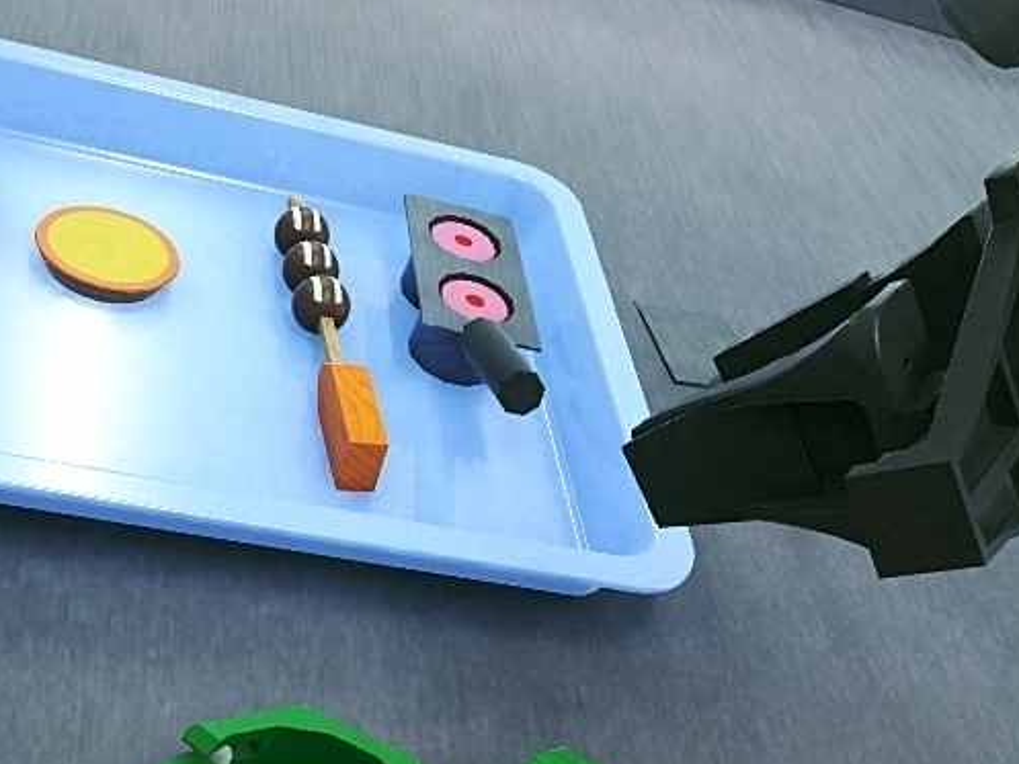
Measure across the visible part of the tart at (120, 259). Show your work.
Actual size ≈ 5.4 cm
Opposite edges: (34, 231), (174, 277)
Size in pixels = √((174 - 34)² + (277 - 231)²) = 147 px
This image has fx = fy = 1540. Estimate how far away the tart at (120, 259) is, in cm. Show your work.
Distance = focal length · actual size / size in pixels = 1540 · 5.4 / 147 = 56.6 cm
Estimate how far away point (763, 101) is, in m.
0.924
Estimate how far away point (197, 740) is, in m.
0.373
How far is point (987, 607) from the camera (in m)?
0.605
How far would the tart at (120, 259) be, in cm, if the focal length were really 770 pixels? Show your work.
Distance = focal length · actual size / size in pixels = 770 · 5.4 / 147 = 28.3 cm
